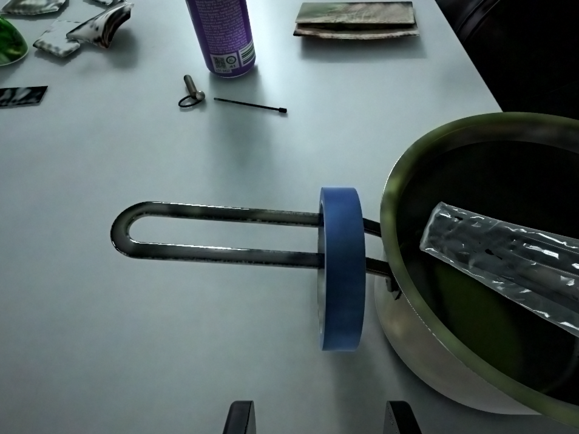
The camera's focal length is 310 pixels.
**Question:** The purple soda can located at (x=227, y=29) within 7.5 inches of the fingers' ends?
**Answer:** nope

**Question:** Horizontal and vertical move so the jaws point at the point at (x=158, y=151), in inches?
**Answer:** left by 6.4; up by 2.9

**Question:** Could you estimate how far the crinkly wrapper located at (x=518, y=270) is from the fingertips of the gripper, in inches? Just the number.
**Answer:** 5.6

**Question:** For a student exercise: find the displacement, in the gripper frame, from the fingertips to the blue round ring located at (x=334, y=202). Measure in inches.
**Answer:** right by 0.4; up by 2.3; forward by 2.8

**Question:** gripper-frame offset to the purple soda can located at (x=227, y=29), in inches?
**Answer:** left by 3.5; up by 8.0; forward by 12.6

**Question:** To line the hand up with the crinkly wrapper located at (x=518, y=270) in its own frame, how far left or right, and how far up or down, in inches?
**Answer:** right by 4.6; up by 0.7

